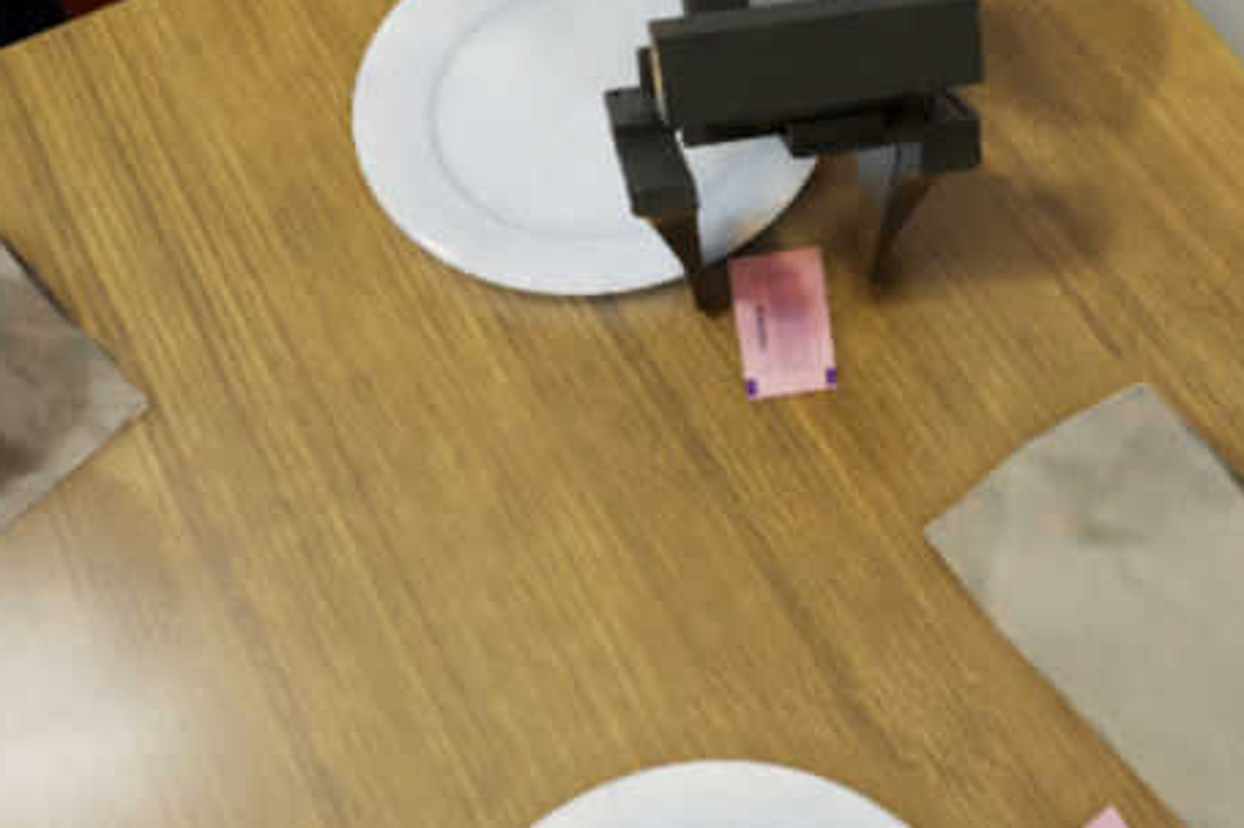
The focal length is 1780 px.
1. Give me the width of the pink packet at x=772, y=282, please. No need to be exact.
0.03 meters
2. Range to the pink packet at x=772, y=282? No need to be exact.
0.67 meters
